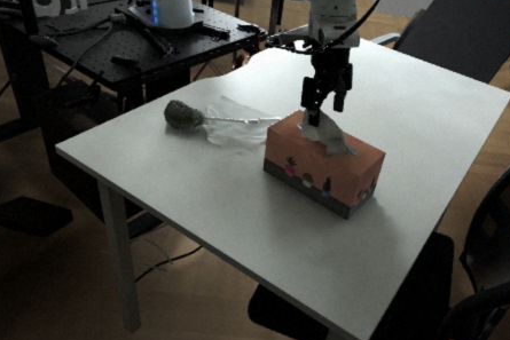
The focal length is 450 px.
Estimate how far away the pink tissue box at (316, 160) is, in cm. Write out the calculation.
True size ≈ 26.7 cm
Edges: (267, 136), (374, 190)
Apparent size = √((374 - 267)² + (190 - 136)²) = 120 px
Distance from the camera = focal length × true size / apparent size = 450 × 26.7 / 120 = 100.1 cm
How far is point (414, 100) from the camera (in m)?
1.442
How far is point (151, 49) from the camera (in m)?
1.390
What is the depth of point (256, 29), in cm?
158.6
